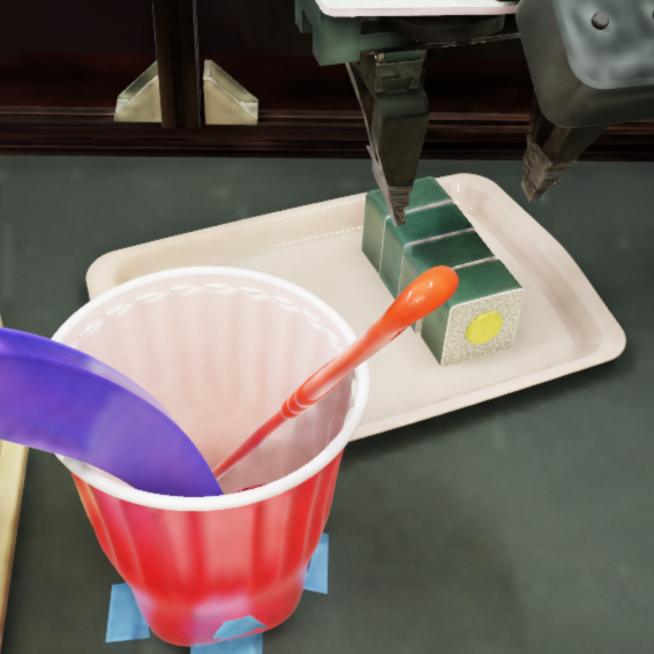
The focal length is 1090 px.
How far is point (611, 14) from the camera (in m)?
0.320
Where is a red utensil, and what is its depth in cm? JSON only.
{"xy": [411, 306], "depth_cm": 24.3}
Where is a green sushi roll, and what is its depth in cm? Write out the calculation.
Pixel: (411, 233)
Edges: (379, 269), (454, 204)
Apparent size = sqrt((454 - 379)^2 + (269 - 204)^2) = 99 px
Actual size: about 4.7 cm
Depth = focal length * actual size / apparent size = 1090 * 4.7 / 99 = 51.7 cm
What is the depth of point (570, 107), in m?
0.323
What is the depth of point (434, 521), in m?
0.430
